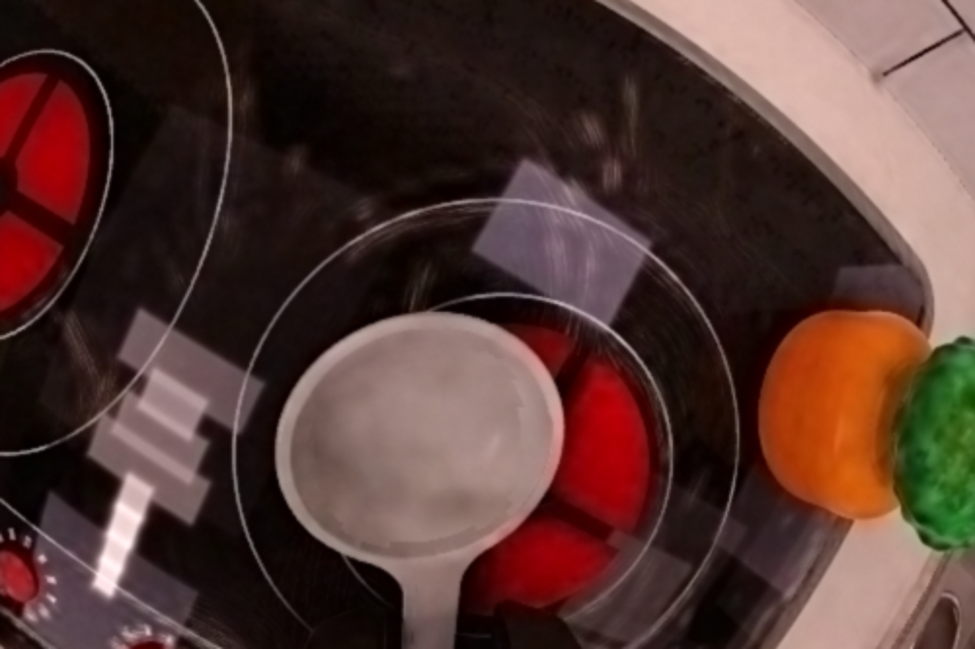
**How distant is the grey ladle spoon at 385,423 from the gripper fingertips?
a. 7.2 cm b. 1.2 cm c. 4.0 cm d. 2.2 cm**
c. 4.0 cm

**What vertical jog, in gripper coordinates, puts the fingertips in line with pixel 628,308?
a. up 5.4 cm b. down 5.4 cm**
a. up 5.4 cm

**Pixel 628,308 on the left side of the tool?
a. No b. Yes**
a. No

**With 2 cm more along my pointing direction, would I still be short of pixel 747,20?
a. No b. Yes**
b. Yes

